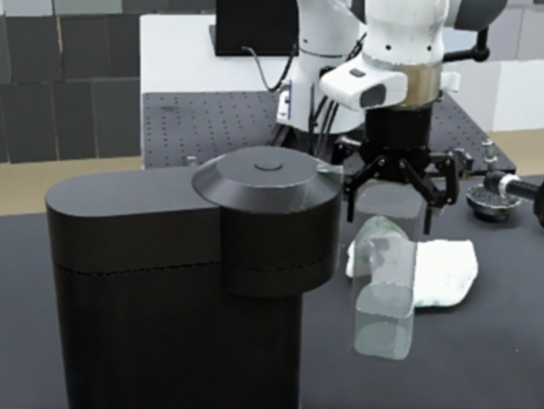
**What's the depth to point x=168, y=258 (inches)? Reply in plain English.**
Measured from the camera, point x=168, y=258 is 34.4 inches away.

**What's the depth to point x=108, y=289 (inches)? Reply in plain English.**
Measured from the camera, point x=108, y=289 is 34.5 inches away.

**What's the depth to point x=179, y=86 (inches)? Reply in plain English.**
Measured from the camera, point x=179, y=86 is 82.5 inches away.

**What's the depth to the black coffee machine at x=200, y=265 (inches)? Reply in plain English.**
Measured from the camera, the black coffee machine at x=200, y=265 is 34.9 inches away.

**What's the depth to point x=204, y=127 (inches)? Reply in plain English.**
Measured from the camera, point x=204, y=127 is 72.0 inches away.

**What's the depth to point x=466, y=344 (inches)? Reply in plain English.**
Measured from the camera, point x=466, y=344 is 46.1 inches away.

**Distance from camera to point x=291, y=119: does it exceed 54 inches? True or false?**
true

